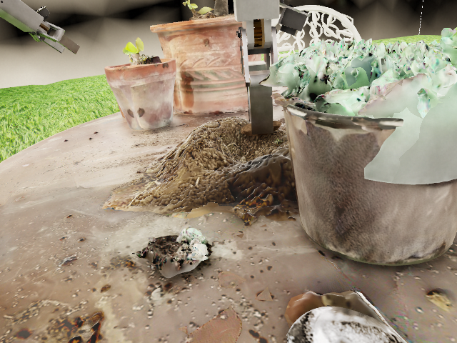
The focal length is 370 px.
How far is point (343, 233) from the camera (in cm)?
24.8
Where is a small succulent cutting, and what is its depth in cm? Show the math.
Pixel: (171, 253)
Opposite edges: (149, 261), (208, 240)
Size in the image = sqrt((208 - 149)**2 + (261 - 240)**2) = 63 px
Actual size ~ 4.6 cm
Distance = focal length * actual size / size in the image = 370 * 4.6 / 63 = 27.0 cm
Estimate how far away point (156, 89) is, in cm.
57.6
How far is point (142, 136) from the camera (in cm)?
57.7
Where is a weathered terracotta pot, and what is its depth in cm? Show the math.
Pixel: (142, 95)
Opposite edges: (140, 55), (140, 130)
Size in the image = 130 - 55 = 75 px
Actual size ~ 11.7 cm
Distance = focal length * actual size / size in the image = 370 * 11.7 / 75 = 57.7 cm
